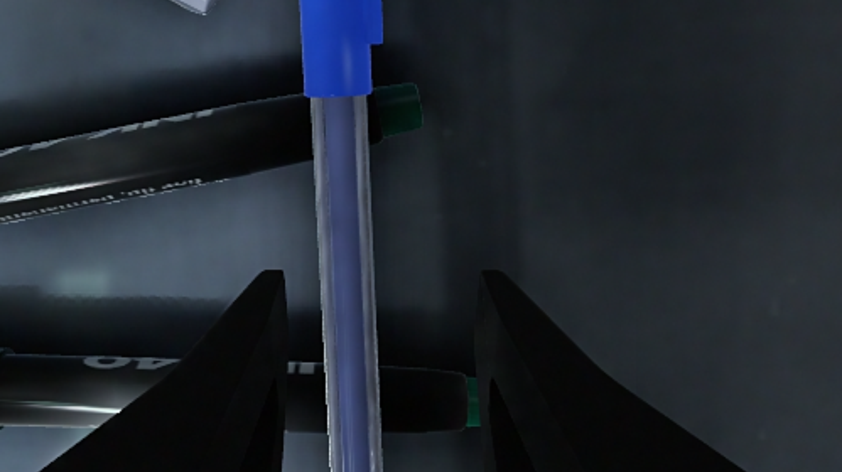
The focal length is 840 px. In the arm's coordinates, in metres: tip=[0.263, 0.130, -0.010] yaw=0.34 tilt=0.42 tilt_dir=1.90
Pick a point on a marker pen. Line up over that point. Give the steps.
Marker pen: at (176, 166)
Going straight down, the gripper lands at: (378, 245)
Error right in the image ≈ -0.034 m
Error up in the image ≈ 0.016 m
Image right, in the arm's axes = (cos(yaw), sin(yaw)) = (cos(0.34), sin(0.34)) = (0.943, 0.333)
Image up, in the arm's axes = (-sin(yaw), cos(yaw)) = (-0.333, 0.943)
Move = error right · image right + error up · image up = -0.034 · (0.943, 0.333) + 0.016 · (-0.333, 0.943) = (-0.037, 0.004) m
Goal = tip + move = (0.263, 0.130) + (-0.037, 0.004) = (0.226, 0.134) m
Distance to move = √((-0.037)² + 0.004²) = 0.037 m
Already lined up (within 0.02 m)? 0.037 ≥ 0.02, so no
